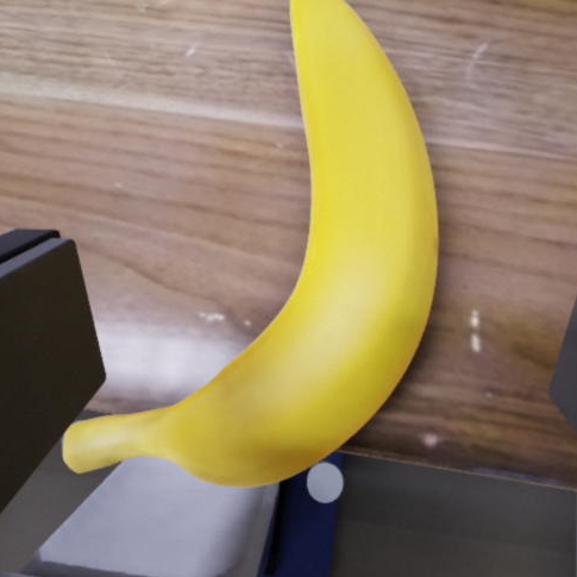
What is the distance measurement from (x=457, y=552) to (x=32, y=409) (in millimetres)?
1067

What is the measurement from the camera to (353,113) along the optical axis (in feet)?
0.344

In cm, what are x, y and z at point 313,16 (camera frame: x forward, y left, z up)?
(12.1, -0.8, 8.6)

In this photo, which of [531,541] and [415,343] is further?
[531,541]

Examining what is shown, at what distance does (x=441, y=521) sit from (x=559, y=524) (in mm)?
257

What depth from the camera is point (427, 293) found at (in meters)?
0.102

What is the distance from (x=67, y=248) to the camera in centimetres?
6.1

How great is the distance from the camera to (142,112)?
15.2 centimetres

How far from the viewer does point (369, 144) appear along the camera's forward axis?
101 millimetres

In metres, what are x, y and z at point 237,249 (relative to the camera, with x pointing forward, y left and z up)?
(0.138, 0.017, 0.014)

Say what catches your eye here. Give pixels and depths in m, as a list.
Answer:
- banana [299,376]: 0.096 m

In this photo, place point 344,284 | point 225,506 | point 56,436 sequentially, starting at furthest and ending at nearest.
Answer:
1. point 225,506
2. point 344,284
3. point 56,436

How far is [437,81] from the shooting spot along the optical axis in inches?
5.61

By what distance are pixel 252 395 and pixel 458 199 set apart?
9.5 centimetres

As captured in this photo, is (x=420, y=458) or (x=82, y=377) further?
(x=420, y=458)

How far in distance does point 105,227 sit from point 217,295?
0.156 ft

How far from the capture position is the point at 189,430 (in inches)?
4.13

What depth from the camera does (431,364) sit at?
12.4 cm
